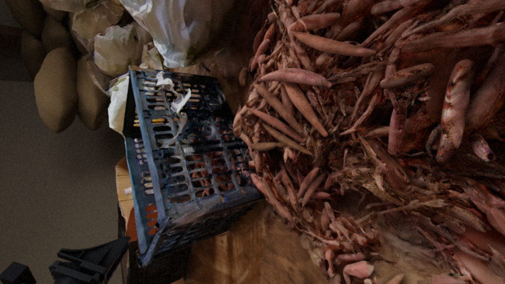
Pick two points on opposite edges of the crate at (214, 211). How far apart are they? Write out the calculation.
Physical size ~ 55.7 cm
Edge pixels: (182, 72), (202, 240)
Size in the image = sqrt((202 - 182)**2 + (240 - 72)**2) = 169 px
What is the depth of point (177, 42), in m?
0.601
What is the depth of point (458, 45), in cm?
22.0
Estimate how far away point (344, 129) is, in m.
0.343
